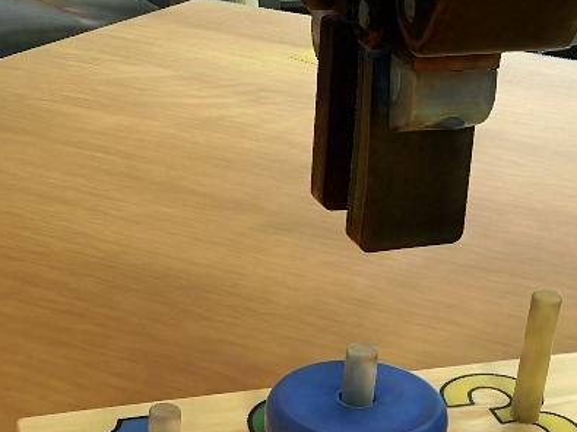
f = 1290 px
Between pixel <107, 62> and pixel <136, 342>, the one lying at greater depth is pixel <107, 62>.
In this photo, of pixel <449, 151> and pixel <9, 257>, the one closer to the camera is pixel <449, 151>.
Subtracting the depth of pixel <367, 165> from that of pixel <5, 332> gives 11cm.
